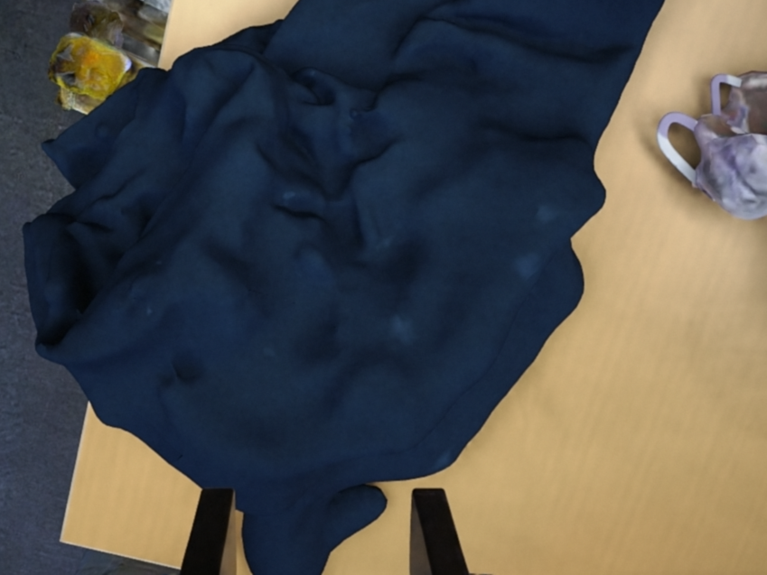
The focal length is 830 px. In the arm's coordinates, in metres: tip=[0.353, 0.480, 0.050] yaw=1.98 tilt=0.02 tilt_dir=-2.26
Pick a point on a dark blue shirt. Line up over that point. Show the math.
Dark blue shirt: at (325, 162)
Going straight down, the gripper lands at: (323, 368)
Error right in the image ≈ 0.000 m
Error up in the image ≈ 0.061 m
Image right, in the arm's axes = (cos(yaw), sin(yaw)) = (cos(1.98), sin(1.98)) = (-0.398, 0.917)
Image up, in the arm's axes = (-sin(yaw), cos(yaw)) = (-0.917, -0.398)
Move = error right × image right + error up × image up = 0.000 × (-0.398, 0.917) + 0.061 × (-0.917, -0.398) = (-0.056, -0.024) m
Target = tip + move = (0.353, 0.480) + (-0.056, -0.024) = (0.297, 0.456) m
Distance to move = √((-0.056)² + (-0.024)²) = 0.061 m
Lined up already (within 0.02 m)? 0.061 ≥ 0.02, so no
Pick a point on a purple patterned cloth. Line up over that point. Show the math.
Purple patterned cloth: at (731, 177)
Going straight down, the gripper lands at: (323, 368)
Error right in the image ≈ 0.158 m
Error up in the image ≈ 0.052 m
Image right, in the arm's axes = (cos(yaw), sin(yaw)) = (cos(1.98), sin(1.98)) = (-0.398, 0.917)
Image up, in the arm's axes = (-sin(yaw), cos(yaw)) = (-0.917, -0.398)
Move = error right × image right + error up × image up = 0.158 × (-0.398, 0.917) + 0.052 × (-0.917, -0.398) = (-0.111, 0.124) m
Target = tip + move = (0.353, 0.480) + (-0.111, 0.124) = (0.242, 0.604) m
Distance to move = √((-0.111)² + 0.124²) = 0.166 m
Lined up already (within 0.02 m)? 0.166 ≥ 0.02, so no
